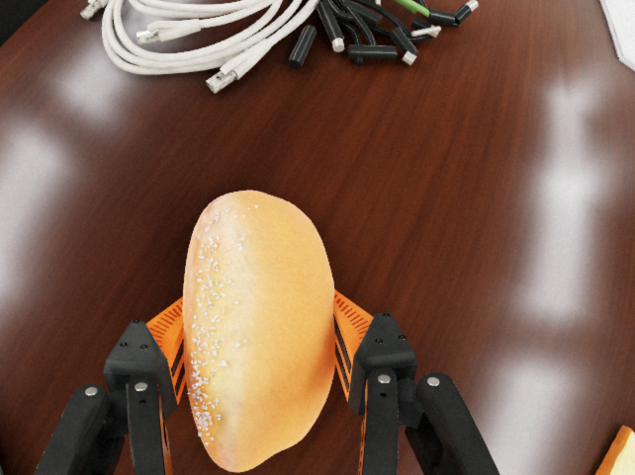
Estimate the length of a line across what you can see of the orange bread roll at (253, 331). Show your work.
Actual size ~ 6.8 cm
Edges: (182, 331), (334, 331)
Size in pixels = 334 - 182 = 152 px
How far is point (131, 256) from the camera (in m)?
0.221
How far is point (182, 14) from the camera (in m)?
0.260
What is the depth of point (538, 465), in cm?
16.3
